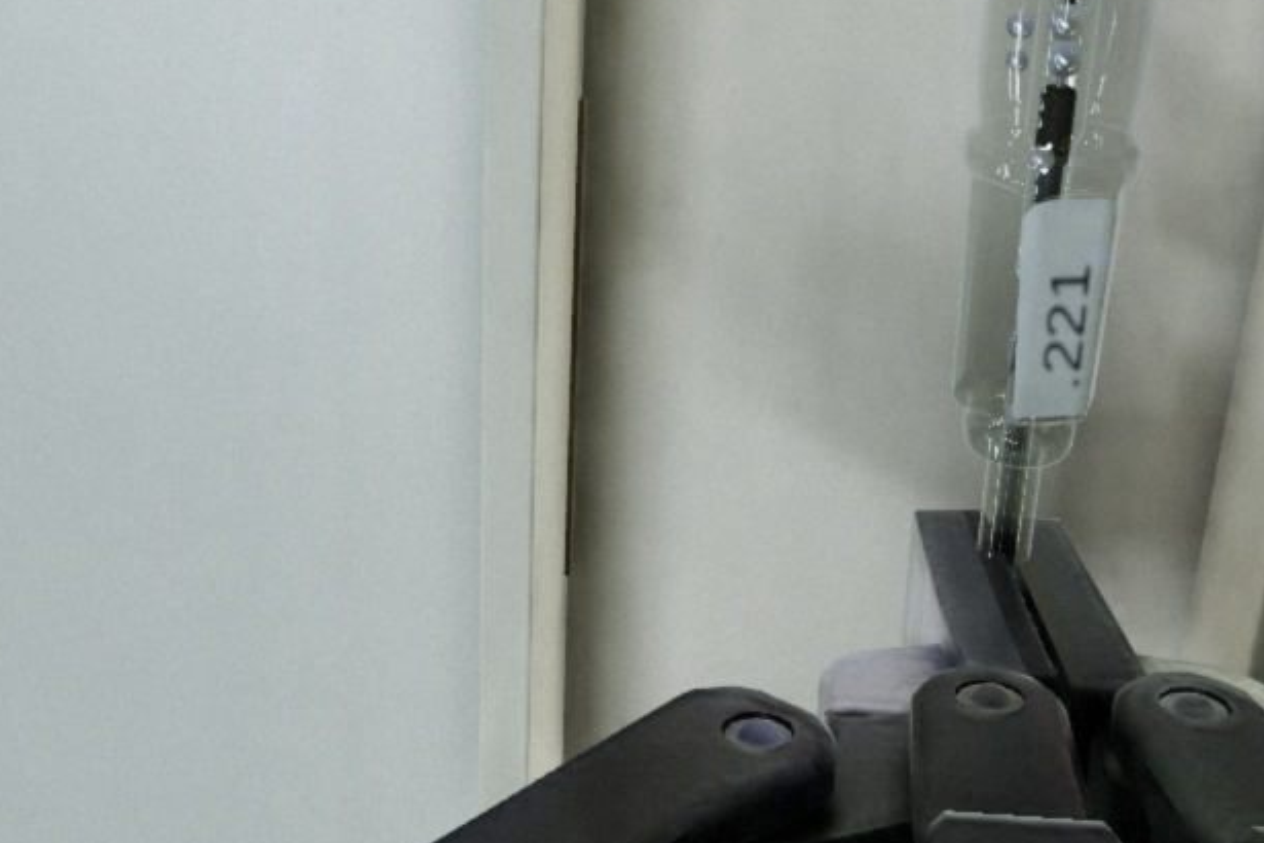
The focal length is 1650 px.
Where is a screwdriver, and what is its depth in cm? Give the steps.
Pixel: (1051, 192)
Edges: (980, 43), (1148, 64)
Size in pixels = √((1148 − 980)² + (64 − 43)²) = 169 px
Actual size ≈ 1.4 cm
Distance from the camera = focal length × actual size / size in pixels = 1650 × 1.4 / 169 = 13.7 cm
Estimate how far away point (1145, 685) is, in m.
0.13
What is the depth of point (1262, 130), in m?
0.19
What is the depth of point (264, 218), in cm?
19.5
